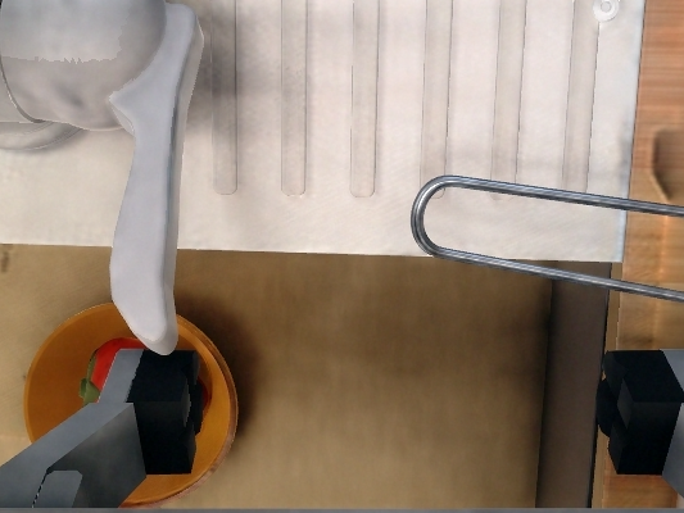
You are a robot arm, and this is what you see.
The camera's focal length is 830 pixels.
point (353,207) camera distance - 22 centimetres
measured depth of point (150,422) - 15 centimetres
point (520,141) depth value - 21 centimetres
